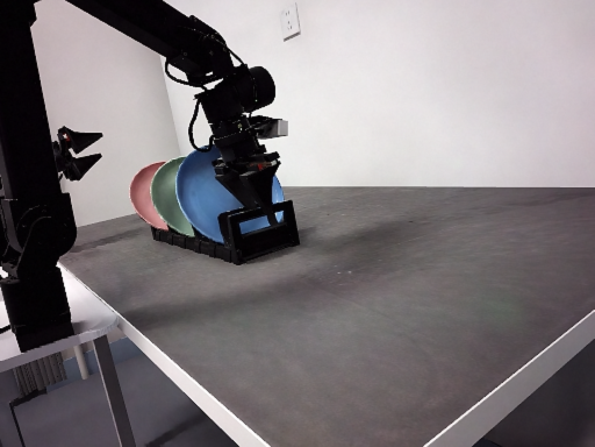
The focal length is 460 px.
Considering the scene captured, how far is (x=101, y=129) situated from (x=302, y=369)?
1.993m

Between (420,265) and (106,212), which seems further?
(106,212)

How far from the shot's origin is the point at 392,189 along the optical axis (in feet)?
3.795

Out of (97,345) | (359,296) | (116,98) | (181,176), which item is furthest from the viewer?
(116,98)

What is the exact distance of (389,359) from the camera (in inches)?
14.35

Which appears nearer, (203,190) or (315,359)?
(315,359)

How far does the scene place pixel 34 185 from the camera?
1.619 feet

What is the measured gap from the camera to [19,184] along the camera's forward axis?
0.484 meters

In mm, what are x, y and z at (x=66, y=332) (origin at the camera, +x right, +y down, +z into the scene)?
(-262, 123, 519)

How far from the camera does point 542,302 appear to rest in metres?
0.418

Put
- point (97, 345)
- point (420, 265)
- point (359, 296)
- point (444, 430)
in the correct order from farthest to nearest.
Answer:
point (97, 345) → point (420, 265) → point (359, 296) → point (444, 430)

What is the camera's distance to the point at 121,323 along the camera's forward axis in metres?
0.572

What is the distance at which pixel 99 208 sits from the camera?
2088 mm

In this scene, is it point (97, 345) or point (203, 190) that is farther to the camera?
point (97, 345)

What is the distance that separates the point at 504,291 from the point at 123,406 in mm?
1339

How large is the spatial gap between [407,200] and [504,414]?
2.297 feet

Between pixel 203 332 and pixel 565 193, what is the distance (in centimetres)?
67.5

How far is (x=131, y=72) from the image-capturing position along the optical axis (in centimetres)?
212.8

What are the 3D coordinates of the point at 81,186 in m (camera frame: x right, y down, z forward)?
(-0.961, -0.163, 2.039)

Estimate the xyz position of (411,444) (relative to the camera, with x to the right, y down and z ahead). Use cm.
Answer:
(6.7, 12.9, 26.8)

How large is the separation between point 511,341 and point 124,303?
18.75 inches

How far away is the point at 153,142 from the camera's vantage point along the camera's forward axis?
2.211 meters

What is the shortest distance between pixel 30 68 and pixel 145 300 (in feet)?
1.007
